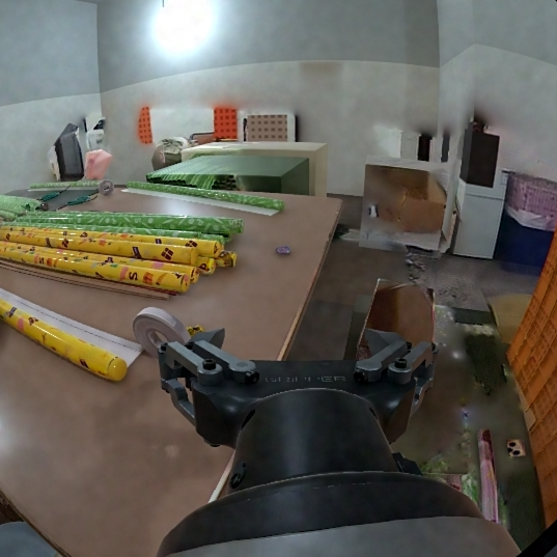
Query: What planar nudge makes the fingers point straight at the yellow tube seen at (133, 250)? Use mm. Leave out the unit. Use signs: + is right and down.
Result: (-262, -42)
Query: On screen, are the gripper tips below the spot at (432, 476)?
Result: no
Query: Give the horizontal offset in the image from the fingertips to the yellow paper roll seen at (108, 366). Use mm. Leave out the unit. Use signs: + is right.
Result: -191
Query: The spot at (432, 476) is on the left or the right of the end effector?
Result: right
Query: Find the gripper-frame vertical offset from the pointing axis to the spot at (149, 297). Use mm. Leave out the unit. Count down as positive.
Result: 25
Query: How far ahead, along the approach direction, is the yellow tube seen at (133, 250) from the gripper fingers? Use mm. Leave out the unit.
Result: 264
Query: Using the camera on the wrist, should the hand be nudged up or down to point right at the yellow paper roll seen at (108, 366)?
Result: down
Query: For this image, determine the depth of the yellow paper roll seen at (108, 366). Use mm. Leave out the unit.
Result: 290
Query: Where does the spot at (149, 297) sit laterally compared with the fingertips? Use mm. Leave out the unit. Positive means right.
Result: -207
